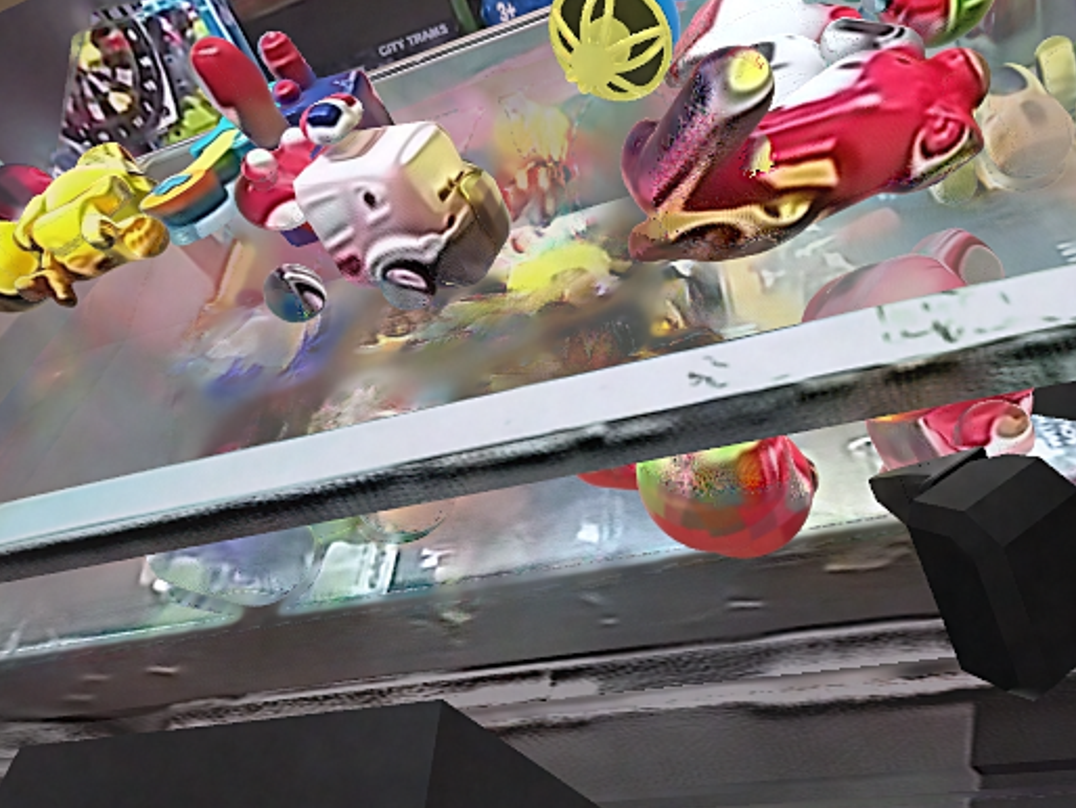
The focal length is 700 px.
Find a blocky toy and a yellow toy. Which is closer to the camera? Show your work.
Blocky toy: pixel (400, 237), depth: about 26.5 cm
Yellow toy: pixel (72, 237), depth: about 37.9 cm
Compare the depths: 26.5 < 37.9
Closer to the camera: blocky toy
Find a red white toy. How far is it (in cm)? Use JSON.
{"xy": [763, 126], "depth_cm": 22.3}
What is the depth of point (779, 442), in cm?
33.2
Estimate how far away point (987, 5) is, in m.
0.270
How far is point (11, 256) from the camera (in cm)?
39.4
